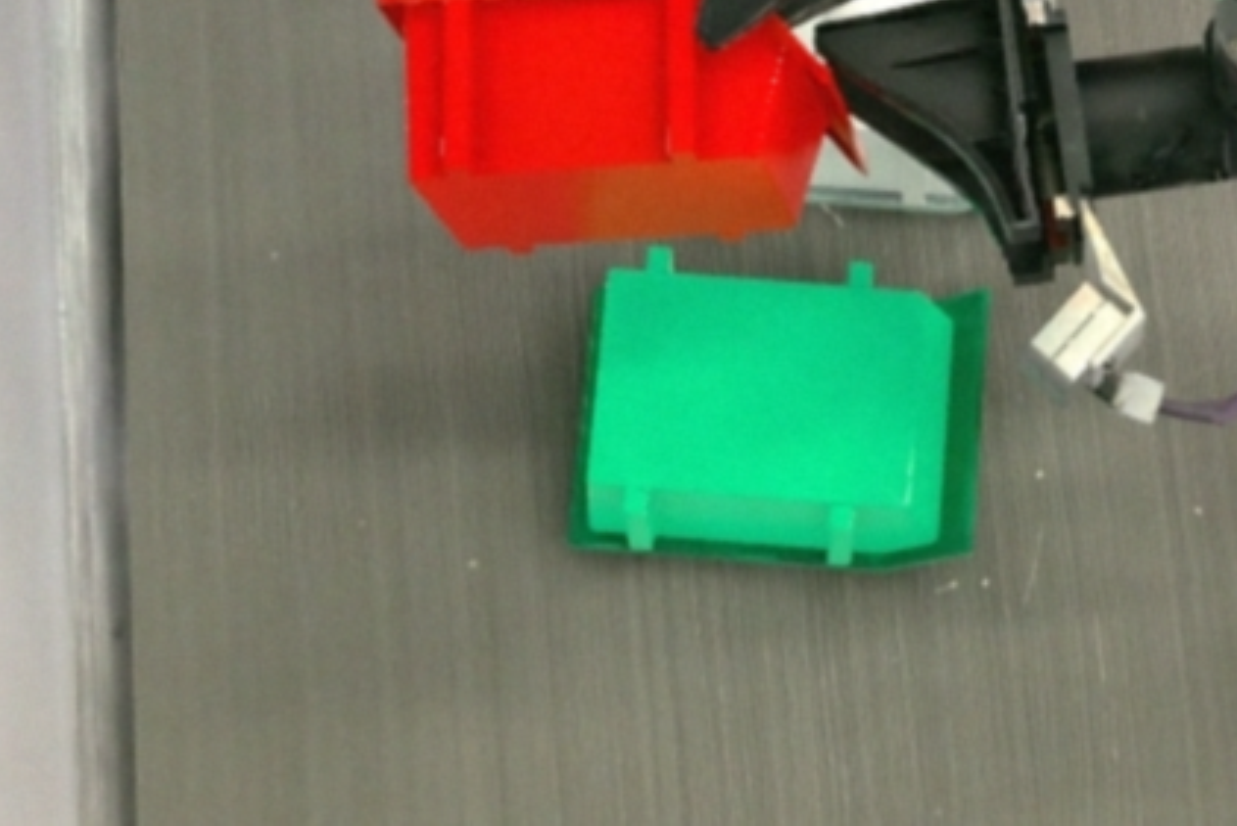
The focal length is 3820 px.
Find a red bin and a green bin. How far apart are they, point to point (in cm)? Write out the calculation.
Red bin: pixel (586, 154), depth ~ 148.6 cm
Green bin: pixel (862, 480), depth ~ 164.8 cm
Offset across the image ~ 17.9 cm
Depth offset = 164.8 - 148.6 = 16.2 cm
Distance = sqrt(offset across the image**2 + depth offset**2) = sqrt(17.9**2 + 16.2**2) = 24.1 cm
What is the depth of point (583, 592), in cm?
171.1
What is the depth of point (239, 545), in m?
1.72
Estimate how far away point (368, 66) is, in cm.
179.3
